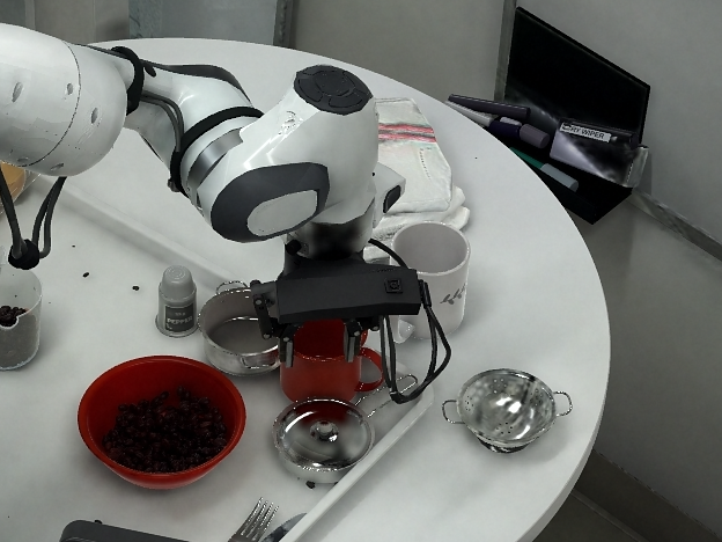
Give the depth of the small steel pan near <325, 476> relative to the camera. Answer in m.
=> ~2.59 metres
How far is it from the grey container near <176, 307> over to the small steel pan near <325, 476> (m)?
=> ~0.26 metres
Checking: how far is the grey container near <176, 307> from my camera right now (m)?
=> ~2.71 metres
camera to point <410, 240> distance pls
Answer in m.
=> ~2.76 metres
